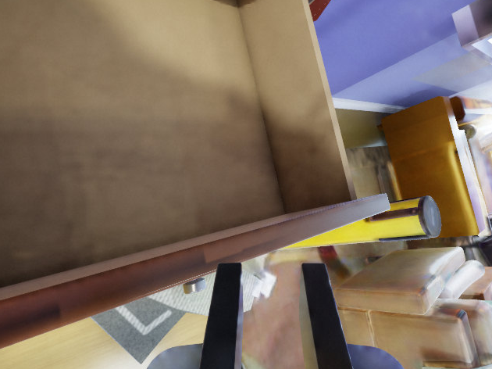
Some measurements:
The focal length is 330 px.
Along the approach direction, how far must the gripper still advance to reach the surface at (31, 297) (inches)? Format: JSON
=> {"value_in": 0.4}
Tell me whether the surface at (31, 297) is left or right of the end effector. Format: JSON
=> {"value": "left"}
How far in front of the end effector tip, along its axis, is the surface at (94, 8) (inches)? Format: JSON
=> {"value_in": 8.9}
